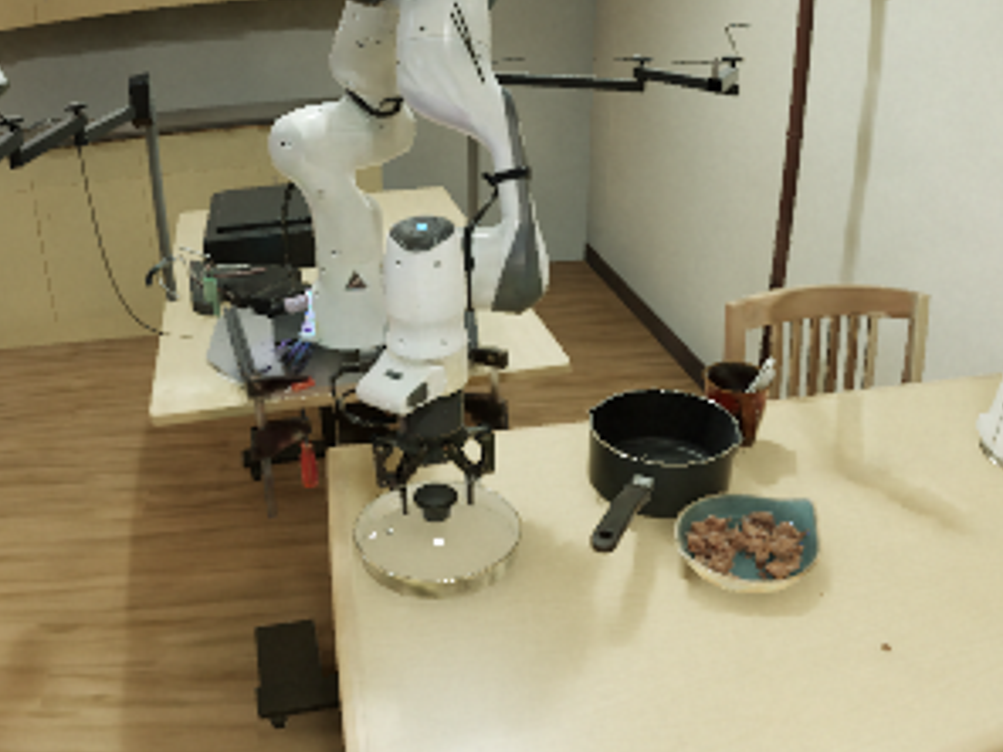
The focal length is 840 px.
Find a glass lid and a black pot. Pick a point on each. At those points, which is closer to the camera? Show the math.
Glass lid: at (448, 543), depth ≈ 95.5 cm
Black pot: at (652, 452), depth ≈ 123.0 cm
Compare the depths: 95.5 < 123.0
Closer: glass lid
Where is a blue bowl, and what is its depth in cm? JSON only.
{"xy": [716, 506], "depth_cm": 107.5}
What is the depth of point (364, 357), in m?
0.962
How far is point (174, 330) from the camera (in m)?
1.471
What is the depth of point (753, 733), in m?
0.761
